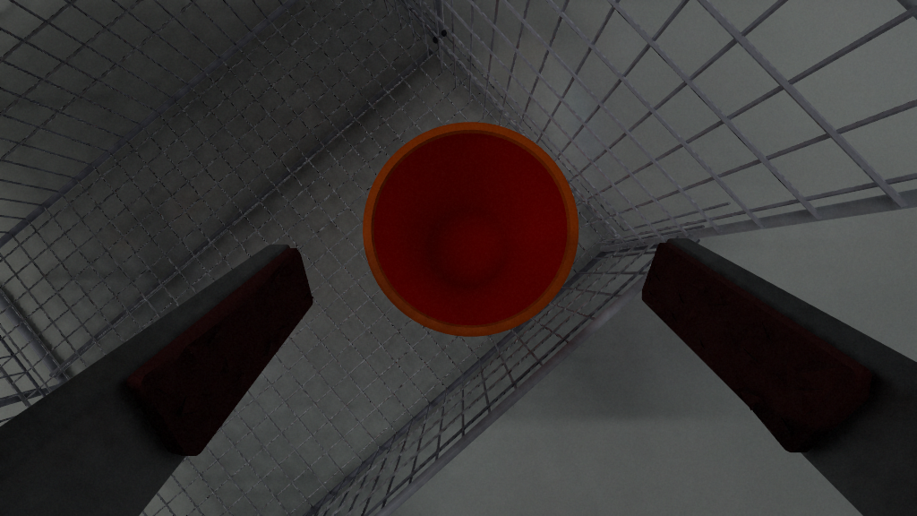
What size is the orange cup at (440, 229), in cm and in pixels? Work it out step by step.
Real span: about 6.9 cm
Opposite edges: (362, 229), (578, 229)
Span in the image = 578 - 362 = 216 px
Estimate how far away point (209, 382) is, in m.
0.045
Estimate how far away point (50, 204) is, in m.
0.184
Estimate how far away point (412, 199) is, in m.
0.129
